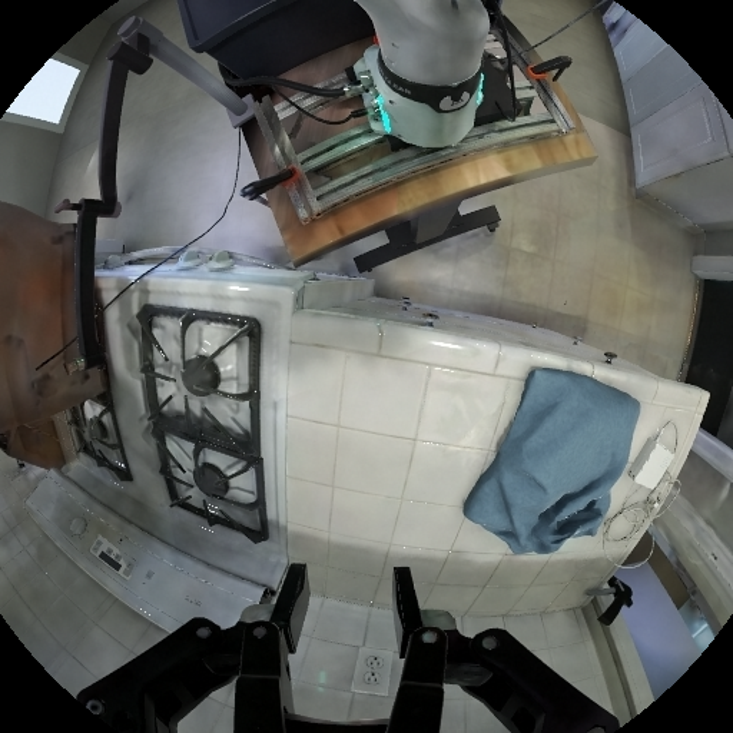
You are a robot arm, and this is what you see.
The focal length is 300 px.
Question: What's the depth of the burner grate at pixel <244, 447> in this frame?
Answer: Approximately 456 millimetres.

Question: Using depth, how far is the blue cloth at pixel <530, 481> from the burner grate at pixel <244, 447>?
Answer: About 433 millimetres apart.

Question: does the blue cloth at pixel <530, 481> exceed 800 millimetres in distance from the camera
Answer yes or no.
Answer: no

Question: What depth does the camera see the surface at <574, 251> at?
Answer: It's 1079 millimetres away.

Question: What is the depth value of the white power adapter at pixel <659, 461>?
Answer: Close to 337 millimetres.

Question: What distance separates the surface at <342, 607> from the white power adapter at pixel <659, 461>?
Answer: 712 millimetres or so.

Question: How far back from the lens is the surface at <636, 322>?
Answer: Roughly 1094 millimetres.

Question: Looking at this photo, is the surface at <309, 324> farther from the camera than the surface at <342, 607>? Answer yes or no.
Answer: no

